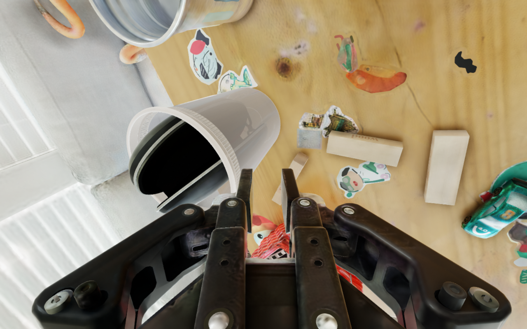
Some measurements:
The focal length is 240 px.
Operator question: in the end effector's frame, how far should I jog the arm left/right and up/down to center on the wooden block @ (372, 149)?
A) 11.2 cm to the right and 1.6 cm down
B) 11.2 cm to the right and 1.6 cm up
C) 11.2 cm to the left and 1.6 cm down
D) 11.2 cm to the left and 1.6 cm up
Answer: A) 11.2 cm to the right and 1.6 cm down
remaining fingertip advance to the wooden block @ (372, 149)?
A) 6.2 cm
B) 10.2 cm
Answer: B) 10.2 cm
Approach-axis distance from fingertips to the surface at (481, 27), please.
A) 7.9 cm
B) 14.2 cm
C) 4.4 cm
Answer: A) 7.9 cm
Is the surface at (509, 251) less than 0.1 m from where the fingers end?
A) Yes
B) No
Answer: B) No
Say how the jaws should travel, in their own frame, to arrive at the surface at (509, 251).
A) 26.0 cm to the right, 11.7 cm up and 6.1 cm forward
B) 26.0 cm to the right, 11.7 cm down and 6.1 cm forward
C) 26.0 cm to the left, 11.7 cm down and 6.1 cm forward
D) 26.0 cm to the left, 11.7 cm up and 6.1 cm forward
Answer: B) 26.0 cm to the right, 11.7 cm down and 6.1 cm forward
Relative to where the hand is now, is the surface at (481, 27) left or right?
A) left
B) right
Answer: B) right
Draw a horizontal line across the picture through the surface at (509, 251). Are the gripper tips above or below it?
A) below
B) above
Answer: B) above
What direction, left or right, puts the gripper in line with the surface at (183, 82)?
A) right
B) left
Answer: B) left
